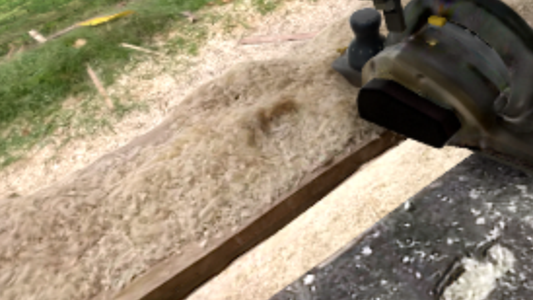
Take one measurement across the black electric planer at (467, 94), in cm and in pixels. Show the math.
Physical size: about 15.6 cm
Edge pixels: (447, 145), (504, 1)
Apparent size = sqrt((504 - 447)^2 + (145 - 1)^2) = 155 px
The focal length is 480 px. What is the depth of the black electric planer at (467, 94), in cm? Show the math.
Depth = focal length * physical size / apparent size = 480 * 15.6 / 155 = 48.3 cm
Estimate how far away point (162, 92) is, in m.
2.19
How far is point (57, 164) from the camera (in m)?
1.92
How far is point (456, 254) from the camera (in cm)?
42.4
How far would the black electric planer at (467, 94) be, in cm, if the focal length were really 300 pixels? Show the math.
Depth = focal length * physical size / apparent size = 300 * 15.6 / 155 = 30.2 cm
